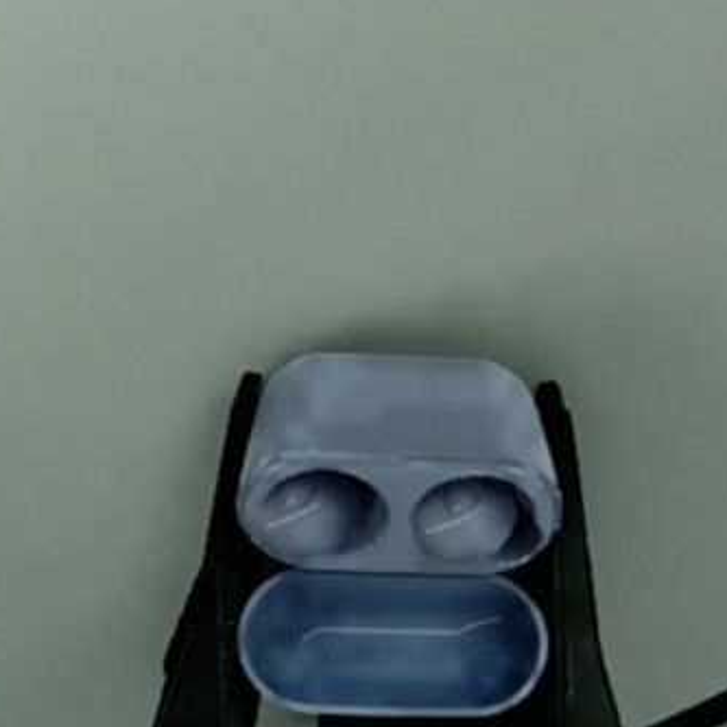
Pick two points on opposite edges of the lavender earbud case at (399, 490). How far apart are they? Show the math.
Physical size ≈ 5.5 cm
Endpoints: (390, 715), (405, 356)
Size in pixels = √((405 − 390)² + (715 − 356)²) = 359 px
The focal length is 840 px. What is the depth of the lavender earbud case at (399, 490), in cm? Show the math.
Depth = focal length × physical size / size in pixels = 840 × 5.5 / 359 = 12.9 cm
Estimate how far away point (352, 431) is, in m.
0.113
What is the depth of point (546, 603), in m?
0.126
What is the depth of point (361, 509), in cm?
11.9
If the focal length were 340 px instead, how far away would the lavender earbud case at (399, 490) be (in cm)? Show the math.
Depth = focal length × physical size / size in pixels = 340 × 5.5 / 359 = 5.2 cm
